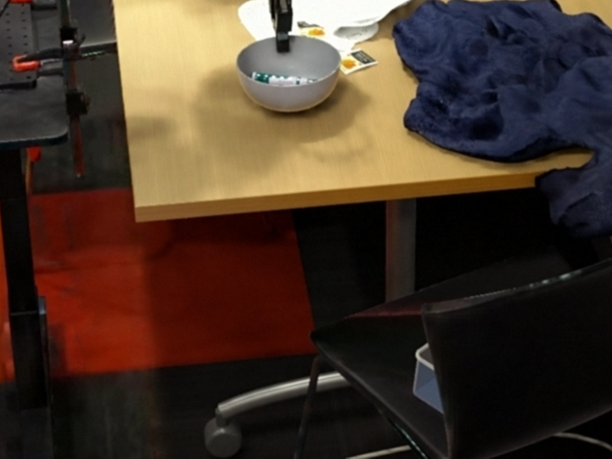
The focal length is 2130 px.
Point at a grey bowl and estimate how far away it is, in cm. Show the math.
Location: (262, 53)
Opposite edges: (237, 73), (339, 73)
Apparent span = 339 - 237 = 102 px
True span ≈ 16.3 cm
Distance = focal length * true span / apparent span = 2130 * 16.3 / 102 = 340.4 cm
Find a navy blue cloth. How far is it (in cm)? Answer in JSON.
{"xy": [567, 99], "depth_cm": 335.2}
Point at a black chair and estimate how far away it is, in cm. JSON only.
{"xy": [538, 314], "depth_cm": 298.2}
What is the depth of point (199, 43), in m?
3.640
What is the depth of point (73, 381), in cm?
401.1
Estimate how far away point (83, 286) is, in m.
4.261
